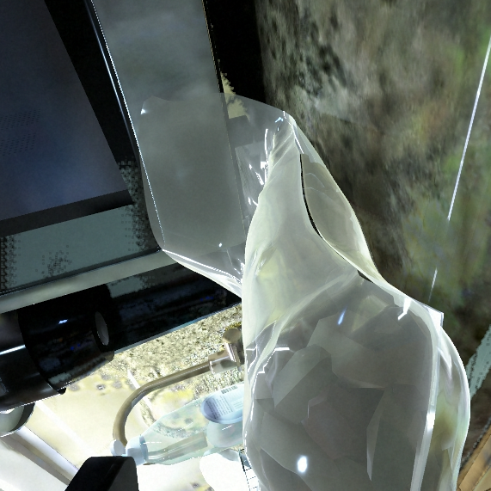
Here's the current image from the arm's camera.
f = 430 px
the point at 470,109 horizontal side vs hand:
right
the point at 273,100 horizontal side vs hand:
left
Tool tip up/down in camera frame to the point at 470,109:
up
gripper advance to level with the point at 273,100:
172 mm
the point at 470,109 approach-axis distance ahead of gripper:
14 mm
